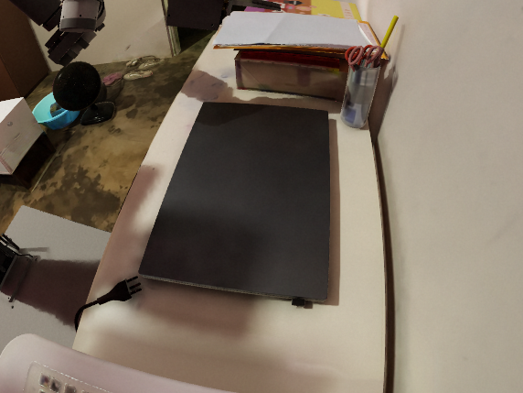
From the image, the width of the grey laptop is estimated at 242 mm.
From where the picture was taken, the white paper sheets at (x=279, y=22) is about 561 mm away.
